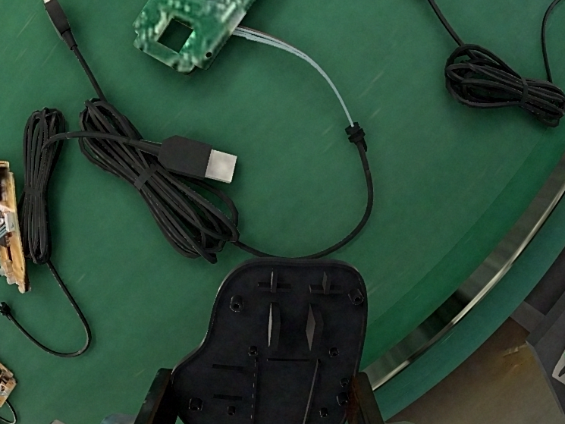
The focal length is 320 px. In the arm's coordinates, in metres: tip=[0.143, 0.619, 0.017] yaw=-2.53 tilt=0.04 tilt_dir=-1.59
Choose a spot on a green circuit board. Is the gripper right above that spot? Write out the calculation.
Green circuit board: at (197, 15)
Where the gripper would land: (263, 324)
Error right in the image: about -0.029 m
Error up in the image: about 0.155 m
Image right, in the arm's axes = (cos(yaw), sin(yaw)) = (cos(-2.53), sin(-2.53)) = (-0.819, -0.574)
Image up, in the arm's axes = (-sin(yaw), cos(yaw)) = (0.574, -0.819)
Move = error right * image right + error up * image up = -0.029 * (-0.819, -0.574) + 0.155 * (0.574, -0.819) = (0.113, -0.110) m
Goal = tip + move = (0.143, 0.619) + (0.113, -0.110) = (0.256, 0.509) m
Length of the move = sqrt(0.113^2 + (-0.110)^2) = 0.158 m
Lined up (within 0.02 m)? 0.158 >= 0.02, so no
